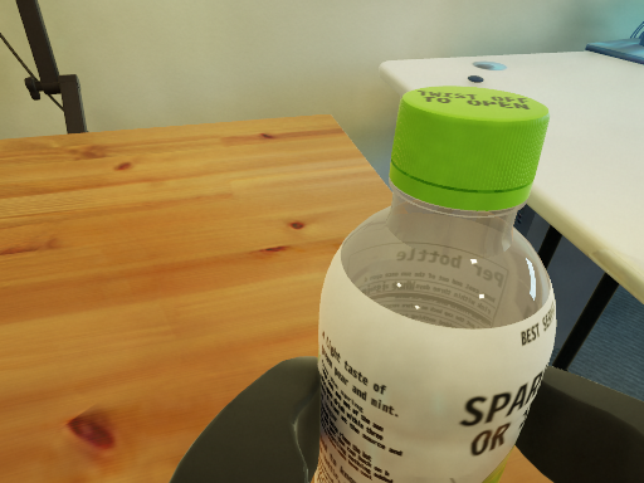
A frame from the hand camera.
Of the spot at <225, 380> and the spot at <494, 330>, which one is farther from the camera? The spot at <225, 380>.
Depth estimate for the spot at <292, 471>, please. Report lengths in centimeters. 7.4 cm.
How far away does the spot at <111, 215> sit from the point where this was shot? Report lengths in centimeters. 45.4 cm.
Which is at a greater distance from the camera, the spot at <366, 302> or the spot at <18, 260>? The spot at <18, 260>.
